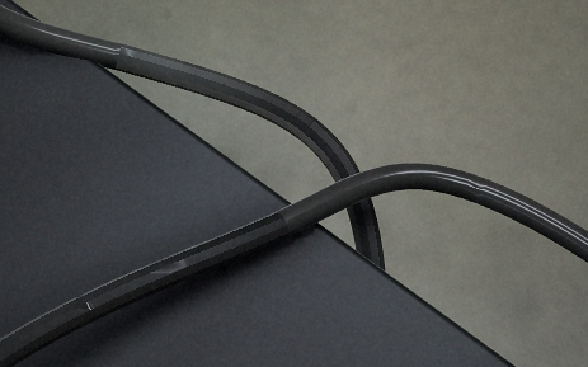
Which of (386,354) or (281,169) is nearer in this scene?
(386,354)

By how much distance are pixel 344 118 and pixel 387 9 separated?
0.07 metres

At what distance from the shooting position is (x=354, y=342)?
0.51 m

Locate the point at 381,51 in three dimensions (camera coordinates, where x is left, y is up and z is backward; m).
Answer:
(-0.048, 0.073, -1.501)

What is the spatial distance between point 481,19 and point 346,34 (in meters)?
0.08

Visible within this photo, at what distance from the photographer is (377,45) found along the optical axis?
1.50 metres

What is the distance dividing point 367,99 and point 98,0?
16.1cm

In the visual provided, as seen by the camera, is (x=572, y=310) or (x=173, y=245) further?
(x=572, y=310)

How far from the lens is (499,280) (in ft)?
4.71

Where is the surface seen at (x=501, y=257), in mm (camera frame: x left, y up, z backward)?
(-110, -39, -1443)

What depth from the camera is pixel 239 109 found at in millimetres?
1480

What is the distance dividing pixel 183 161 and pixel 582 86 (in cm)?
98.4

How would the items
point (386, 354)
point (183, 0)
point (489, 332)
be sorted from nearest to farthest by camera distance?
1. point (386, 354)
2. point (489, 332)
3. point (183, 0)

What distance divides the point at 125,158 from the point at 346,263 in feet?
0.16

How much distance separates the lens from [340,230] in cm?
144.7

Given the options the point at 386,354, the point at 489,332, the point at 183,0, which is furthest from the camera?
the point at 183,0

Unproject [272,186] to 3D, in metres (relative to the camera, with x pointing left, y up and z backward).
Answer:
(0.012, -0.001, -1.458)

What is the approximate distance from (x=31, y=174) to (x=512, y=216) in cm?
9.4

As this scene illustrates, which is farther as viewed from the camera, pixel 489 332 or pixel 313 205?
pixel 489 332

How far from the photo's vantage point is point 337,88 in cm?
148.9

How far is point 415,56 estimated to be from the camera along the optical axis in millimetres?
1500

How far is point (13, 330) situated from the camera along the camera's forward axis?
0.49 metres

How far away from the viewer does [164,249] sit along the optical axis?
1.703 ft
